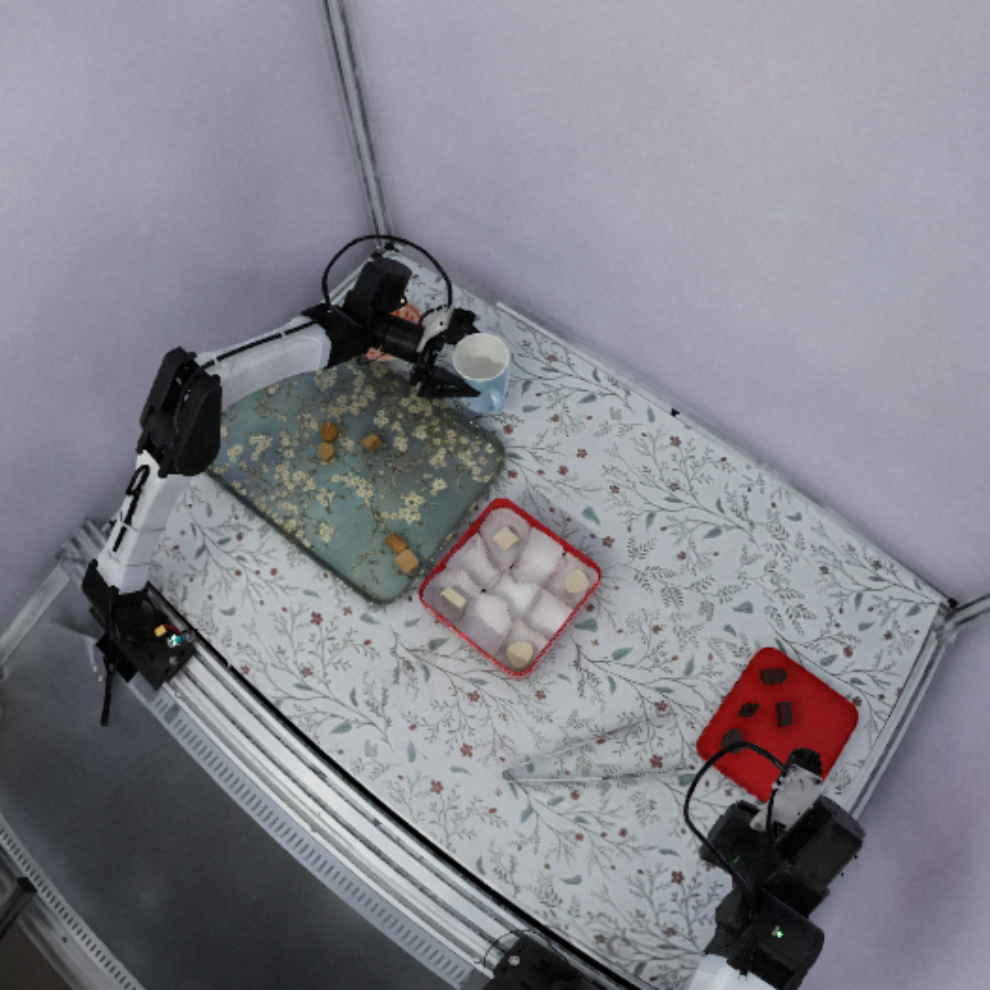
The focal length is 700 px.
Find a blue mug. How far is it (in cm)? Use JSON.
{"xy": [473, 360], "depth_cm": 104.4}
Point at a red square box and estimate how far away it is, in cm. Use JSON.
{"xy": [497, 501], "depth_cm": 96.0}
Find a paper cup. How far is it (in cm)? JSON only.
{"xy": [488, 526], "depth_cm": 98.4}
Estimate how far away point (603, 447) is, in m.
1.041
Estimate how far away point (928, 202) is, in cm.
52.8
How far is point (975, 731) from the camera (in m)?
0.710
